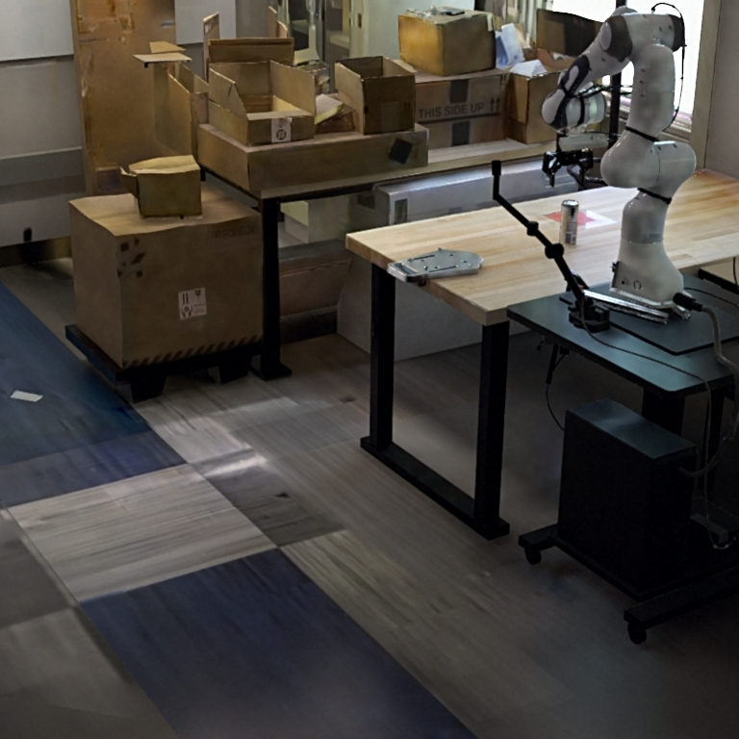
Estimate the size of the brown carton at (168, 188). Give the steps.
Actual size: about 24.2 cm
Edge pixels: (129, 192), (201, 186)
Size in pixels = sqrt((201 - 129)^2 + (192 - 186)^2) = 72 px
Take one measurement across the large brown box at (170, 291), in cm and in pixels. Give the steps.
Actual size: about 67.9 cm
Edge pixels: (75, 293), (262, 291)
Size in pixels = sqrt((262 - 75)^2 + (293 - 291)^2) = 187 px
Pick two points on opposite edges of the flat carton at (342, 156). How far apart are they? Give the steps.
Actual size: about 81.6 cm
Edge pixels: (198, 157), (428, 156)
Size in pixels = sqrt((428 - 198)^2 + (157 - 156)^2) = 230 px
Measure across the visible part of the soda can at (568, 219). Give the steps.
Actual size: about 14.4 cm
Edge pixels: (567, 247), (570, 199)
Size in pixels = sqrt((570 - 567)^2 + (247 - 199)^2) = 48 px
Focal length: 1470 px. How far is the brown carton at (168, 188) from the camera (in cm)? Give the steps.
Distance from the camera = focal length * actual size / size in pixels = 1470 * 24.2 / 72 = 494.1 cm
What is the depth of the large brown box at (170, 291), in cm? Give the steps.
Distance from the camera = focal length * actual size / size in pixels = 1470 * 67.9 / 187 = 533.8 cm
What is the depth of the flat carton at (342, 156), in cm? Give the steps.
Distance from the camera = focal length * actual size / size in pixels = 1470 * 81.6 / 230 = 521.5 cm
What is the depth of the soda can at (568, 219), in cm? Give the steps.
Distance from the camera = focal length * actual size / size in pixels = 1470 * 14.4 / 48 = 441.0 cm
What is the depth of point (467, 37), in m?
5.436
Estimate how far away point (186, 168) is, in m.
4.984
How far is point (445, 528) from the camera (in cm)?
432.5
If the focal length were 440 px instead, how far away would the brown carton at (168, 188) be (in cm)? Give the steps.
Distance from the camera = focal length * actual size / size in pixels = 440 * 24.2 / 72 = 147.9 cm
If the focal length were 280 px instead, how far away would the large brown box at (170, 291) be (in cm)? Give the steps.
Distance from the camera = focal length * actual size / size in pixels = 280 * 67.9 / 187 = 101.7 cm
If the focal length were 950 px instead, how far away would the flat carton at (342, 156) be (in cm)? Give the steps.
Distance from the camera = focal length * actual size / size in pixels = 950 * 81.6 / 230 = 337.0 cm
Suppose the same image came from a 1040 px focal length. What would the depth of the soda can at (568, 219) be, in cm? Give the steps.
Distance from the camera = focal length * actual size / size in pixels = 1040 * 14.4 / 48 = 312.0 cm
